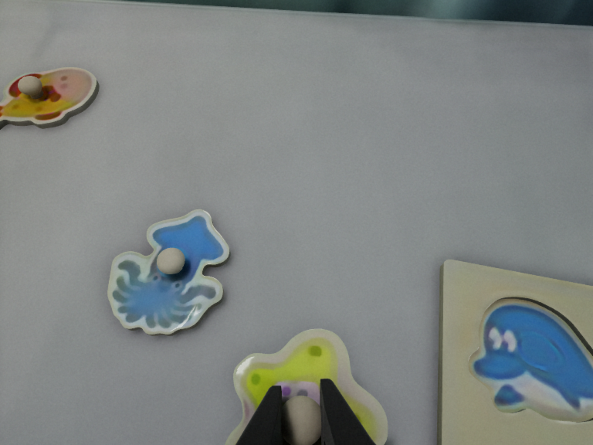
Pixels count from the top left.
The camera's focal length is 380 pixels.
Less than 50 cm from the camera: is that where the spot at pixel (204, 191) is? Reply YES or NO. YES
Looking at this photo, what's the depth of the spot at pixel (127, 344)? Tell me briefly. 16.9 cm from the camera.
Estimate how far from the lens the spot at pixel (312, 292) is. Tell me briefly. Around 18.1 cm.
